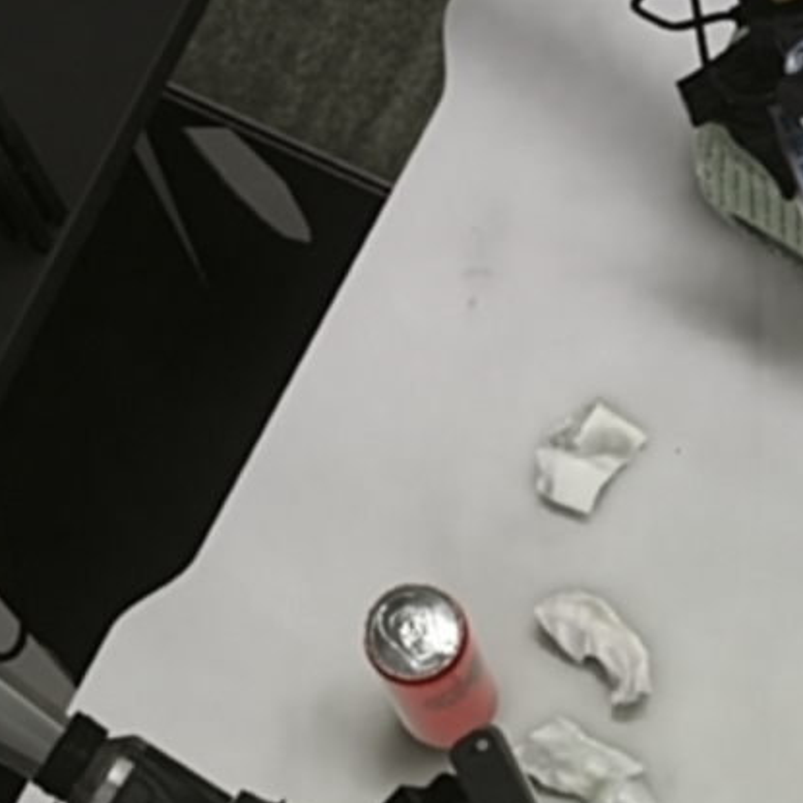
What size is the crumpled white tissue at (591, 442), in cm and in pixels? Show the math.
Real size ~ 6.3 cm
Edge pixels: (548, 497), (617, 411)
Apparent size = sqrt((617 - 548)**2 + (497 - 411)**2) = 110 px
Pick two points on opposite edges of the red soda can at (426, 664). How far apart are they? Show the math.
Real size ~ 5.7 cm
Edge pixels: (383, 688), (475, 637)
Apparent size = sqrt((475 - 383)**2 + (688 - 637)**2) = 105 px
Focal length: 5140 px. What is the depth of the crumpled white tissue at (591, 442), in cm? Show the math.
Distance from the camera = focal length * real size / apparent size = 5140 * 6.3 / 110 = 294.4 cm
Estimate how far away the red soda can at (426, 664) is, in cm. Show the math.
Distance from the camera = focal length * real size / apparent size = 5140 * 5.7 / 105 = 279.0 cm
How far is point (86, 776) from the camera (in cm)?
246.2
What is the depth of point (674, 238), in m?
2.931
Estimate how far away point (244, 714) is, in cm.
289.5
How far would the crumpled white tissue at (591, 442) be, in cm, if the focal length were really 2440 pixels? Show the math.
Distance from the camera = focal length * real size / apparent size = 2440 * 6.3 / 110 = 139.7 cm
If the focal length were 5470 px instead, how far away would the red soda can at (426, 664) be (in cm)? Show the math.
Distance from the camera = focal length * real size / apparent size = 5470 * 5.7 / 105 = 296.9 cm
